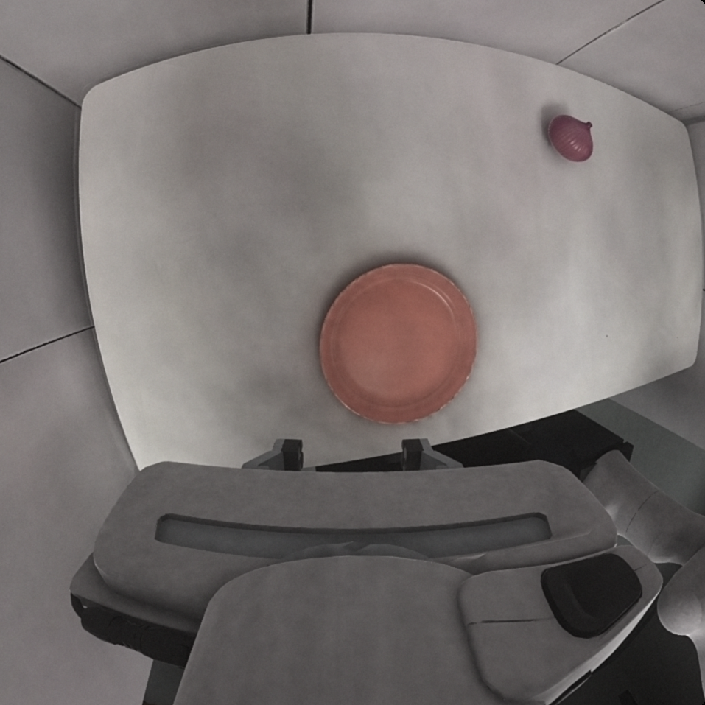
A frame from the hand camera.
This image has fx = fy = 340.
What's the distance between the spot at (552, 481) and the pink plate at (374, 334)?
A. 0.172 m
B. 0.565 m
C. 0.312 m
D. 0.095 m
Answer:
C. 0.312 m
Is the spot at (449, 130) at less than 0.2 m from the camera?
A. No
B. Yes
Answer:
A. No
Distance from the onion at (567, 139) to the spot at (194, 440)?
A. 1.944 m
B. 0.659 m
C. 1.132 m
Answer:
B. 0.659 m
